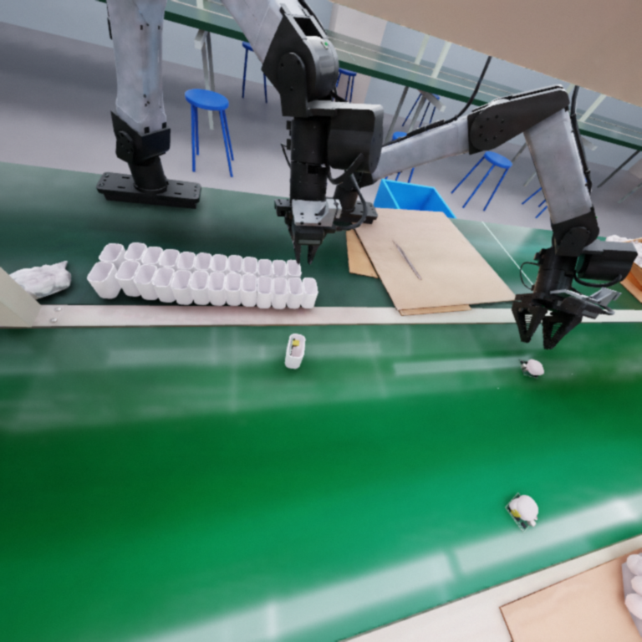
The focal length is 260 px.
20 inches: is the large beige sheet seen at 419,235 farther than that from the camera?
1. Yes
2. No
1
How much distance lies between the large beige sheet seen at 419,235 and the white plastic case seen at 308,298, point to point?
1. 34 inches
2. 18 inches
2
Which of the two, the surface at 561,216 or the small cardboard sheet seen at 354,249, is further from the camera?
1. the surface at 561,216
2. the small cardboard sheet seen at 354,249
2
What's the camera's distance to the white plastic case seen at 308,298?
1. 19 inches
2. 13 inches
1
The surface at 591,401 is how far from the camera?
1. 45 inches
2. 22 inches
2
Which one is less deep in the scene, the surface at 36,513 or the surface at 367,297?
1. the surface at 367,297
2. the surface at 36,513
2
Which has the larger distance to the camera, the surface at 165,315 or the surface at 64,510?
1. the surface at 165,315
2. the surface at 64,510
1
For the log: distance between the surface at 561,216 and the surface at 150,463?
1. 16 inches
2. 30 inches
2
